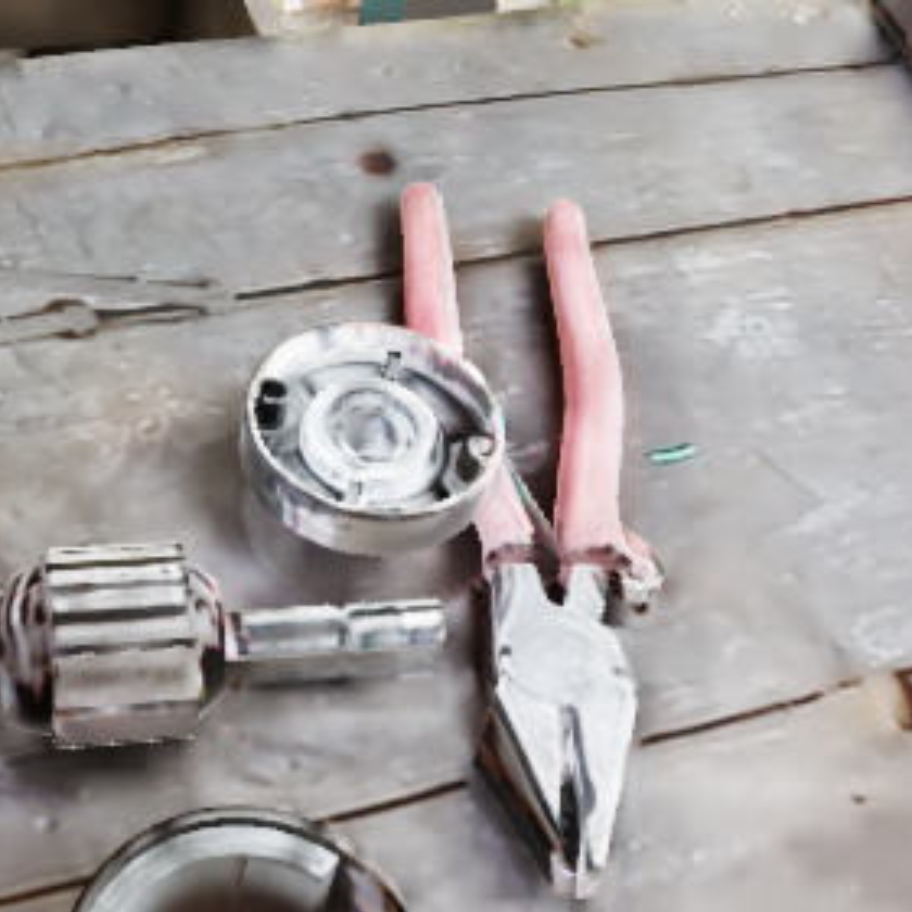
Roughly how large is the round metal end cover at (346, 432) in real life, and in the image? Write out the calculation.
True span: about 5.6 cm
Edges: (244, 407), (495, 470)
Apparent span = sqrt((495 - 244)^2 + (470 - 407)^2) = 259 px
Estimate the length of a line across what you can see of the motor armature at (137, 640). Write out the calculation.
True span: about 3.9 cm
Edges: (132, 544), (144, 742)
Apparent span = sqrt((144 - 132)^2 + (742 - 544)^2) = 198 px
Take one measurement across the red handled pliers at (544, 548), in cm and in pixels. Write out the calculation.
True span: about 4.0 cm
Edges: (482, 548), (651, 548)
Apparent span = 651 - 482 = 169 px
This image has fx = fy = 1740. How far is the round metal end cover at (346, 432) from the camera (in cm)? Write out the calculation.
Distance from the camera = focal length * true span / apparent span = 1740 * 5.6 / 259 = 37.6 cm
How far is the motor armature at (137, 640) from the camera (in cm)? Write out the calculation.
Distance from the camera = focal length * true span / apparent span = 1740 * 3.9 / 198 = 34.3 cm
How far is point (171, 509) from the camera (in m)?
0.396
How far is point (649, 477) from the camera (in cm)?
42.3
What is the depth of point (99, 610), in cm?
32.8
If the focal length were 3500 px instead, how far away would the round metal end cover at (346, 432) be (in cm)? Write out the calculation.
Distance from the camera = focal length * true span / apparent span = 3500 * 5.6 / 259 = 75.7 cm
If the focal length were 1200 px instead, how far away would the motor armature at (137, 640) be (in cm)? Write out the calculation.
Distance from the camera = focal length * true span / apparent span = 1200 * 3.9 / 198 = 23.6 cm
